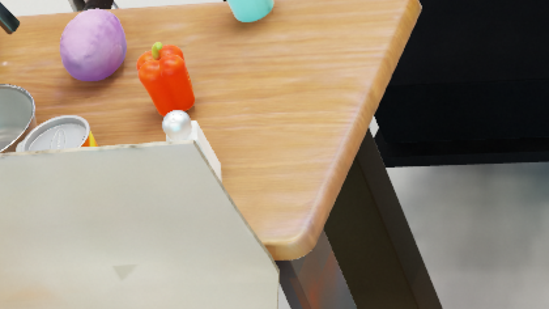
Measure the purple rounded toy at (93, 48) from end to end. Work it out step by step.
True size ≈ 6.7 cm
Opposite edges: (93, 9), (93, 80)
Size in the image = 80 - 9 = 71 px
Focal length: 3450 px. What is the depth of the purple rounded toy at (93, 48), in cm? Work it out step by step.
Depth = focal length × true size / size in the image = 3450 × 6.7 / 71 = 325.6 cm
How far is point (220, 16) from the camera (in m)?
3.237
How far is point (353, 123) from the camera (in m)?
3.030
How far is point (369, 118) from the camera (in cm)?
304.9
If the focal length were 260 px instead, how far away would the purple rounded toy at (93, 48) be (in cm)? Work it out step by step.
Depth = focal length × true size / size in the image = 260 × 6.7 / 71 = 24.5 cm
